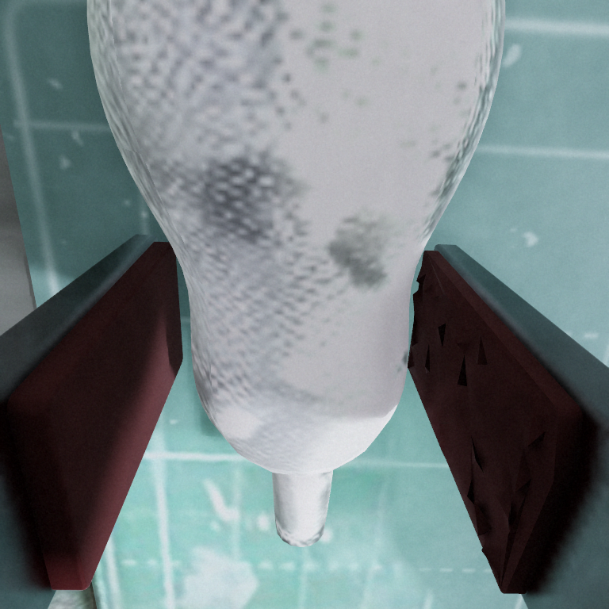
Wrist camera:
Operator: Give an estimate of the distance between point (371,327) and the white plaster figurine at (293,313).
Robot: Close to 10 millimetres.
Operator: Is point (564,103) farther from the camera than the white plaster figurine at (293,313)? Answer yes or no.
Robot: yes
Operator: Depth reading at point (288,411)?
Robot: Depth: 60 millimetres.
Operator: What's the length of the vector from point (338,504) to point (143,600)?
Robot: The distance is about 65 millimetres.
Operator: Measure how far point (288,411) and point (600,218) are from each other.
Robot: They're about 75 millimetres apart.
Operator: Which has the larger depth value, point (600,218) or point (143,600)?
Robot: Looks like point (143,600).
